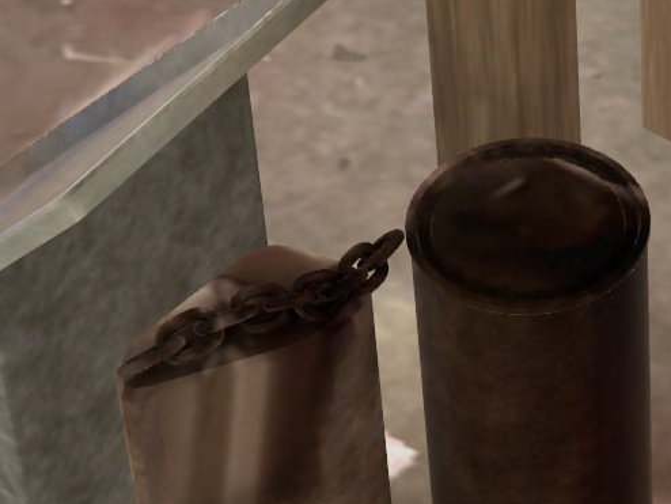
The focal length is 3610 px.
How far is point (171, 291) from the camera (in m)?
1.597
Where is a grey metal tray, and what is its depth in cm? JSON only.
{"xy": [67, 184], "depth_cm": 154.8}
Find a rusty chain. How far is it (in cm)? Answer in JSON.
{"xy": [163, 340], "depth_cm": 142.1}
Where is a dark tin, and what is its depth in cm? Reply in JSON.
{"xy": [524, 432], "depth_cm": 148.3}
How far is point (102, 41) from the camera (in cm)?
188.0
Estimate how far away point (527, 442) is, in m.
1.487
